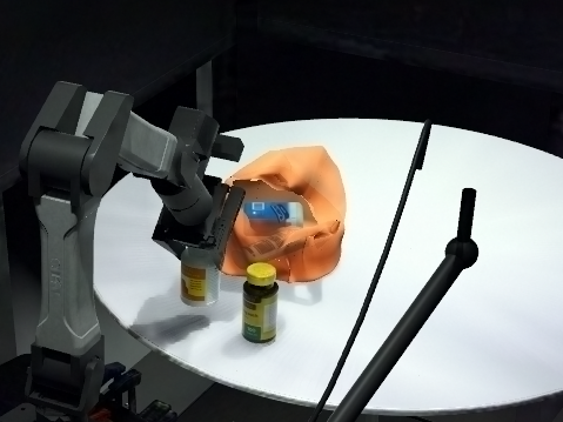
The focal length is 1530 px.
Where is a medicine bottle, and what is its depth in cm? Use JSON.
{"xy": [260, 297], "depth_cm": 209.3}
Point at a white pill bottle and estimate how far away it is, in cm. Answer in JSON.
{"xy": [202, 270], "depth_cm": 212.4}
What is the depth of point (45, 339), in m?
1.801
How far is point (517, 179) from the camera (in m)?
2.545
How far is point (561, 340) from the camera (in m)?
2.130
